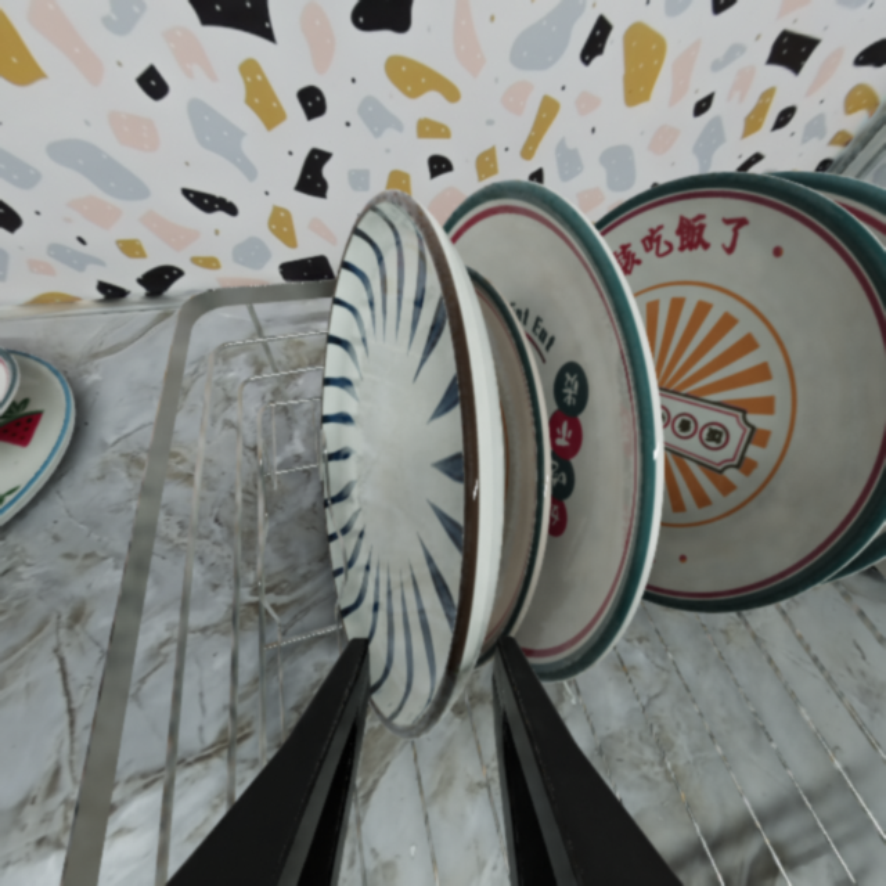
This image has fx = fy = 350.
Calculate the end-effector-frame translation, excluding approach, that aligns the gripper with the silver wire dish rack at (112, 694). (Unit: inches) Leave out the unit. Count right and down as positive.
-4.0, 1.2
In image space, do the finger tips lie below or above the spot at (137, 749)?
above
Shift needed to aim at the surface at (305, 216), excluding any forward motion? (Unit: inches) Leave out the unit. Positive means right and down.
-5.4, -5.8
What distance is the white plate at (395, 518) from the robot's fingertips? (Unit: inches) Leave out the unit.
2.6
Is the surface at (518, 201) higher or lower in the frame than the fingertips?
higher
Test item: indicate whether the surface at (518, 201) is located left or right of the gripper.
right
